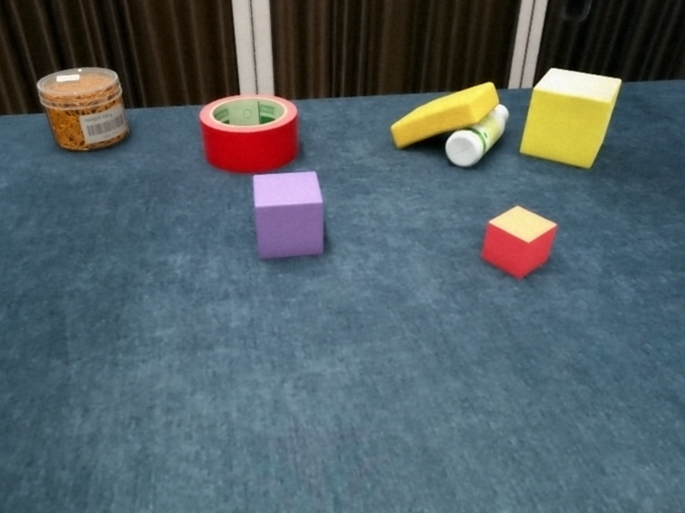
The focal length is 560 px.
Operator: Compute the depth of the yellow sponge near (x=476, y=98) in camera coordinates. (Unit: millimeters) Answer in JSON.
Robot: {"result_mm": 561}
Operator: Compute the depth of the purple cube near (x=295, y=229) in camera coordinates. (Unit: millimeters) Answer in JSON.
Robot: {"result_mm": 437}
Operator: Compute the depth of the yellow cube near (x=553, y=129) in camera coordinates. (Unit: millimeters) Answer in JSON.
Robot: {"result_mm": 579}
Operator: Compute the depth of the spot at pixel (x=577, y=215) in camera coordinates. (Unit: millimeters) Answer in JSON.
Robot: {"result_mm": 511}
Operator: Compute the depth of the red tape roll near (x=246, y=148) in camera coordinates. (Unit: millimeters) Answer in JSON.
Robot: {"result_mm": 551}
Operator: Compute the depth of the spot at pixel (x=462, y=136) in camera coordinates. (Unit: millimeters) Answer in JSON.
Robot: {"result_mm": 562}
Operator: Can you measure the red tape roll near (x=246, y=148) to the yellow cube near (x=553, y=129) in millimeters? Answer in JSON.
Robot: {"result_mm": 311}
